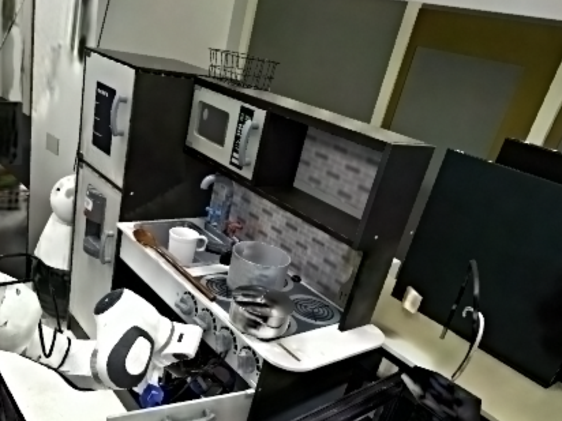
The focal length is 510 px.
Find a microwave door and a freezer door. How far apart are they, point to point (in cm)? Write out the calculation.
Microwave door: at (210, 126), depth ≈ 121.9 cm
Freezer door: at (105, 79), depth ≈ 127.3 cm
Gap across the image ≈ 29.5 cm
Depth gap = 127.3 - 121.9 = 5.4 cm
Total distance = sqrt(gap across the image^2 + depth gap^2) = sqrt(29.5^2 + 5.4^2) = 30.0 cm
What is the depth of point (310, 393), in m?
1.057
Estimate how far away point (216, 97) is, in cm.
118.1
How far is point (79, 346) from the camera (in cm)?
95.7
